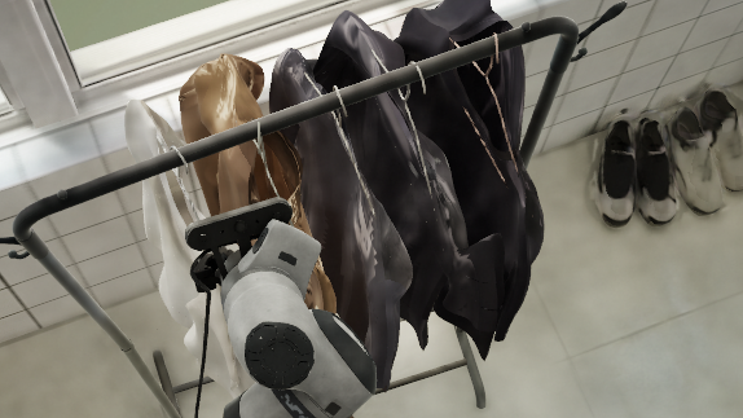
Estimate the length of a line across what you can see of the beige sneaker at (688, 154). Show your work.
Real span ≈ 27.6 cm
Opposite edges: (675, 112), (708, 214)
Span in pixels = √((708 − 675)² + (214 − 112)²) = 107 px
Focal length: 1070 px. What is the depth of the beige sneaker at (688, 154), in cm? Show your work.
Depth = focal length × real span / span in pixels = 1070 × 27.6 / 107 = 276.0 cm
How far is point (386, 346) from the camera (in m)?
1.600
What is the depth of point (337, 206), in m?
1.667
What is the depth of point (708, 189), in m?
2.712
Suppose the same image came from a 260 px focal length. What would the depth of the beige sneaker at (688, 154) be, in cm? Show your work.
Depth = focal length × real span / span in pixels = 260 × 27.6 / 107 = 67.1 cm
